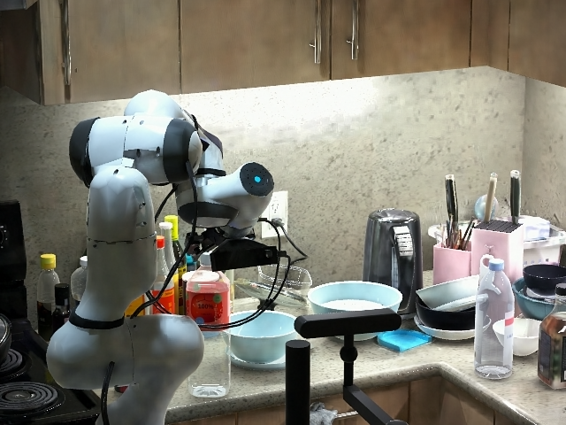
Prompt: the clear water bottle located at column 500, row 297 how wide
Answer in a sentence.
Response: The physical width of the clear water bottle located at column 500, row 297 comes out to 0.08 m.

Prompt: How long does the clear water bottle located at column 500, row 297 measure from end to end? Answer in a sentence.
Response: The longest measurement of the clear water bottle located at column 500, row 297 is around 0.23 m.

